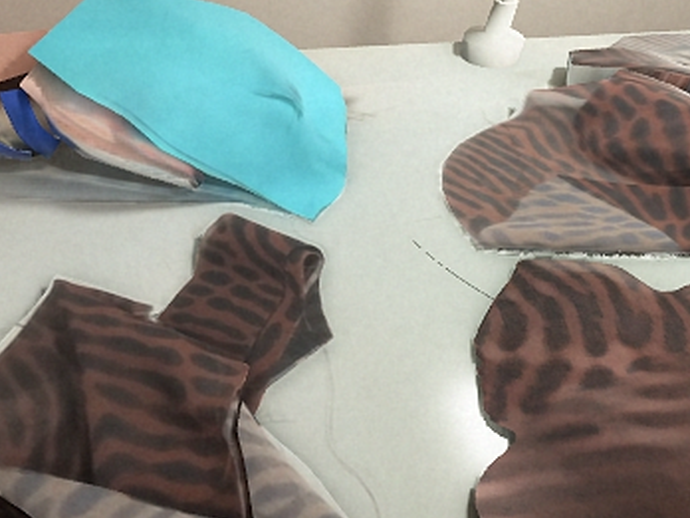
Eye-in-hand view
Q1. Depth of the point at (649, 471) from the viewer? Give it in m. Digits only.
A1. 0.175

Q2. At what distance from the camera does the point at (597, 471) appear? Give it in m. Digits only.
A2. 0.177

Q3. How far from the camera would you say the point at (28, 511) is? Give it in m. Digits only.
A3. 0.137

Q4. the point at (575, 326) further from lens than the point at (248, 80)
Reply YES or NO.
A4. NO

